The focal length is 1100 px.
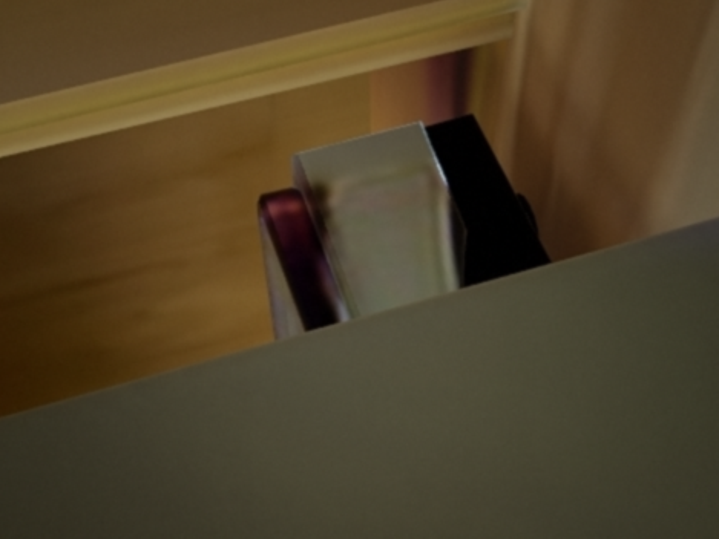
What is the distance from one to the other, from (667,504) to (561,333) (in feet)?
0.09

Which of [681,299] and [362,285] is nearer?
[681,299]

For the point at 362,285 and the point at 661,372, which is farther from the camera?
the point at 362,285

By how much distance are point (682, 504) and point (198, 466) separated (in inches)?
2.39

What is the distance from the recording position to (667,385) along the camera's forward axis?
145 mm

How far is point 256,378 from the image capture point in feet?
0.48

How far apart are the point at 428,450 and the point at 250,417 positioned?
0.02 metres

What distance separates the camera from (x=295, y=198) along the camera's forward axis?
465 millimetres

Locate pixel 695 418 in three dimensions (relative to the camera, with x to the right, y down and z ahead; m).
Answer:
(0.044, 0.019, 0.141)

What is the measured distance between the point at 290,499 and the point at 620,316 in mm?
53

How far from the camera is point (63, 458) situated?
0.461 ft

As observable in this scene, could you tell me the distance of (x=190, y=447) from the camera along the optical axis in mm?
141

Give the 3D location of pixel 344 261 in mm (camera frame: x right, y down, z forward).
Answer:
(-6, -3, 433)

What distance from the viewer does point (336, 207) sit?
450 millimetres

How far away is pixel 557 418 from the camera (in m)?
0.14

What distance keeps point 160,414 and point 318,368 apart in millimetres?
22

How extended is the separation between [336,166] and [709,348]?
0.32m

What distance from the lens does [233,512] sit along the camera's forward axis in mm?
135

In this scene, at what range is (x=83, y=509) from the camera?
5.34 inches

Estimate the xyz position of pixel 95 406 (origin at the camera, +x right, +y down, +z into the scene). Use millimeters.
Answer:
(-35, 18, 146)
